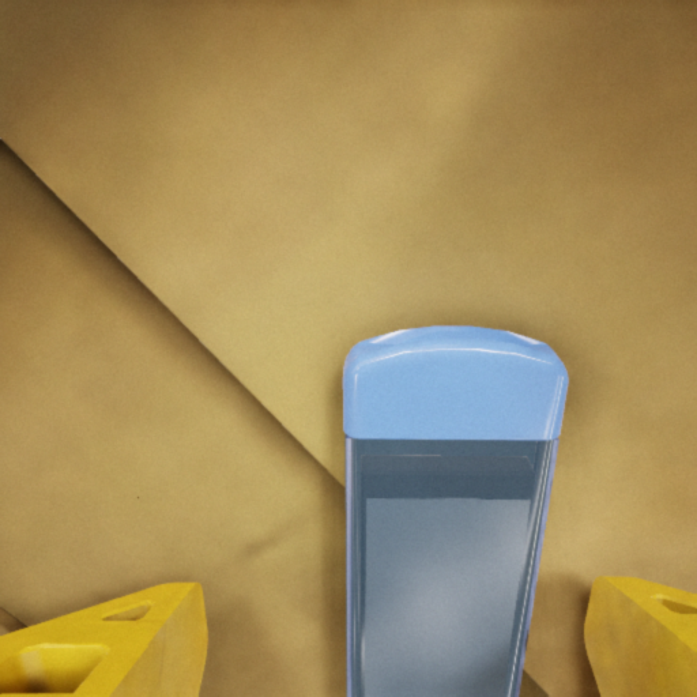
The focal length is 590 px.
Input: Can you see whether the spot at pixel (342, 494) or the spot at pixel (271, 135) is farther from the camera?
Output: the spot at pixel (342, 494)
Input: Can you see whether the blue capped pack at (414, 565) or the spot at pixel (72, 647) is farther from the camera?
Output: the blue capped pack at (414, 565)
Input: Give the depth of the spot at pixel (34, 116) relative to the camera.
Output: 0.076 meters
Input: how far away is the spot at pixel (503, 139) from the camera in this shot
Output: 0.076 meters
